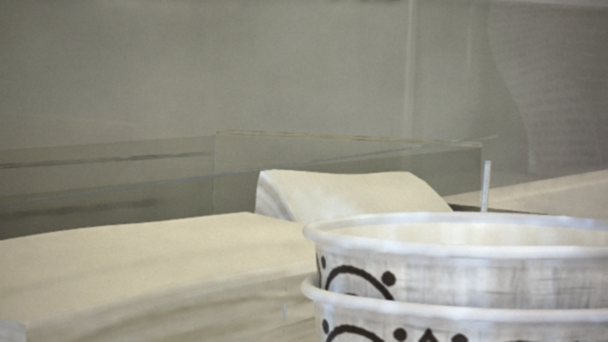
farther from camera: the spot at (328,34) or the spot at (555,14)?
spot at (555,14)
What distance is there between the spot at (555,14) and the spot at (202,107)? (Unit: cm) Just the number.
35.2
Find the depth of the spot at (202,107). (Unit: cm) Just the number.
71.5
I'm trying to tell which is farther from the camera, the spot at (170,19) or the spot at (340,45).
spot at (340,45)
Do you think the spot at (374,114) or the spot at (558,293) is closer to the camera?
spot at (558,293)
